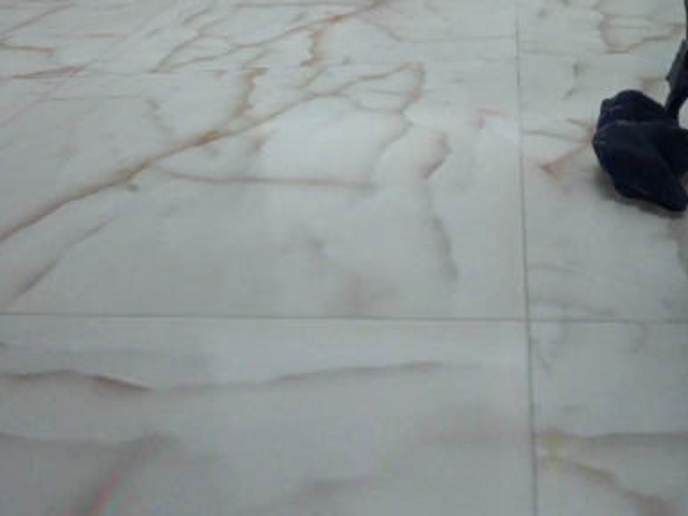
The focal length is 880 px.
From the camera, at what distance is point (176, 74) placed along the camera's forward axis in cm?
116.4

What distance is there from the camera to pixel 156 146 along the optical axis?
0.929 m

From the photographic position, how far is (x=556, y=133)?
0.860 meters

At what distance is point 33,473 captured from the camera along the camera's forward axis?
486 mm

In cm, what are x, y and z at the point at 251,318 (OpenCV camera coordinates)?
(-6.4, 4.2, 60.9)

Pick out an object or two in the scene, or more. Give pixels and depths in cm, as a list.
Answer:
- dark navy cloth (644,133): 72.6 cm

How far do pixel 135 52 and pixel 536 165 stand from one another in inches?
28.31

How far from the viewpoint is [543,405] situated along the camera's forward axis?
0.498 m

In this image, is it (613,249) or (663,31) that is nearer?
(613,249)

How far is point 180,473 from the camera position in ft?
1.559

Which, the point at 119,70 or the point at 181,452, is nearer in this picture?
the point at 181,452

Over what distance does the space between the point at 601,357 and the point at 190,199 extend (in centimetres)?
41.2

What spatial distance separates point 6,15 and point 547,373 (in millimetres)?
1414

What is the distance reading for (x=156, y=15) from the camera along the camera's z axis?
1495 millimetres

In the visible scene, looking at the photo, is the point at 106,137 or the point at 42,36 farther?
the point at 42,36

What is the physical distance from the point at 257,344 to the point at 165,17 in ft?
3.411

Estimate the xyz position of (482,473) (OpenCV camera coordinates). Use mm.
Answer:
(72, 112, 455)

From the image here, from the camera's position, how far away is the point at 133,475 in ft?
1.565
